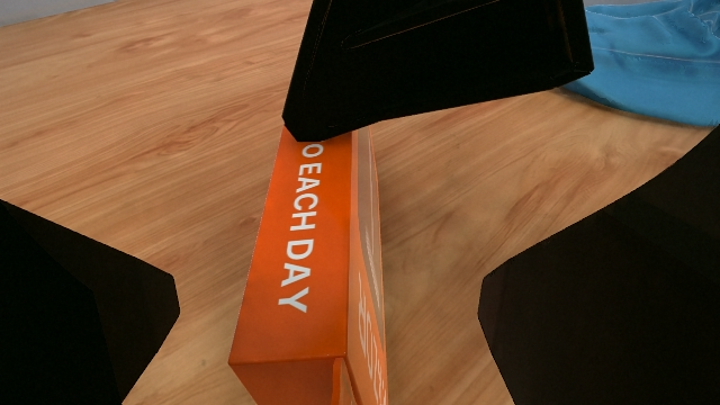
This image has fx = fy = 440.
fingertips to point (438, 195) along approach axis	159 mm
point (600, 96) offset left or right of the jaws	196 mm right
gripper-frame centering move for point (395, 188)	30 mm right, 38 mm down
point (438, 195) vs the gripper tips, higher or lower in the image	higher
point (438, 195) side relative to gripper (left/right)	right
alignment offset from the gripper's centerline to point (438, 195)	56 mm right, 40 mm down
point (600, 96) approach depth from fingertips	255 mm
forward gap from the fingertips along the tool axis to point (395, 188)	165 mm
